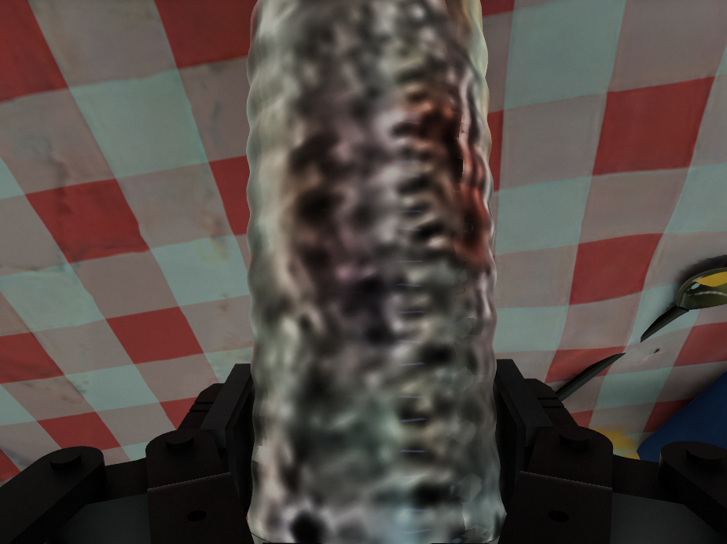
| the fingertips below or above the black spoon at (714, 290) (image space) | below |
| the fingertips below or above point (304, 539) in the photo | above |
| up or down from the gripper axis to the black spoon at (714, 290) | down |
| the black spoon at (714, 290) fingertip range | 25.9 cm |
